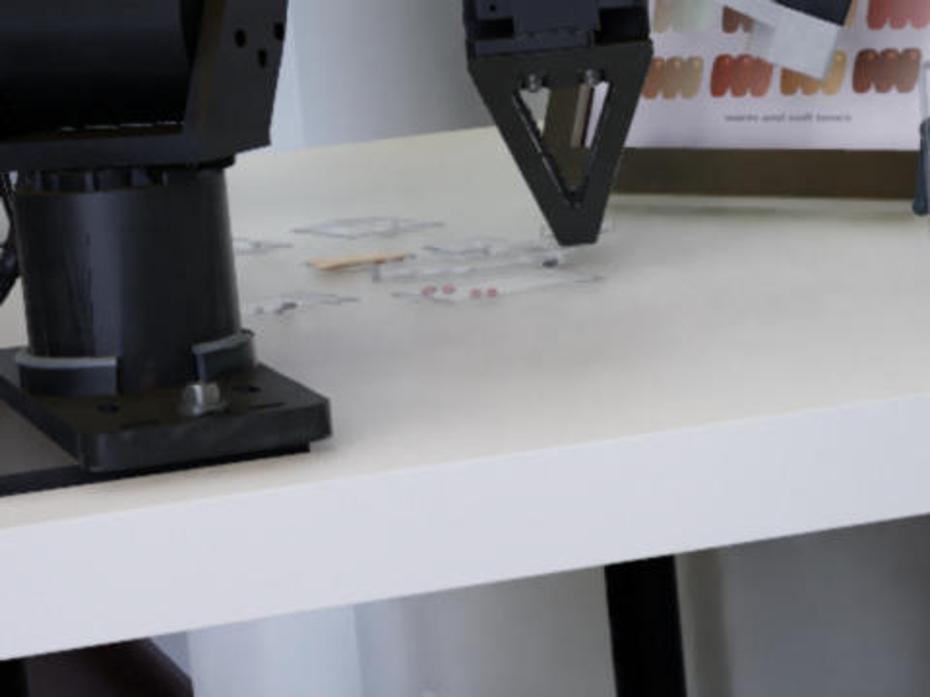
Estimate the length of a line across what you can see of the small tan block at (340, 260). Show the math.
Actual span ≈ 4.7 cm
Edges: (298, 265), (414, 254)
Span in the image = √((414 - 298)² + (265 - 254)²) = 117 px
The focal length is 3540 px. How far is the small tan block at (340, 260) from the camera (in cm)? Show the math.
Depth = focal length · actual span / span in the image = 3540 · 4.7 / 117 = 142.2 cm
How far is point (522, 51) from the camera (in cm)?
127.8
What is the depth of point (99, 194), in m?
1.008
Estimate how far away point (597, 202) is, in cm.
130.3
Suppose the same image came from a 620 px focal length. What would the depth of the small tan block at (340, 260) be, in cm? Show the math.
Depth = focal length · actual span / span in the image = 620 · 4.7 / 117 = 24.9 cm
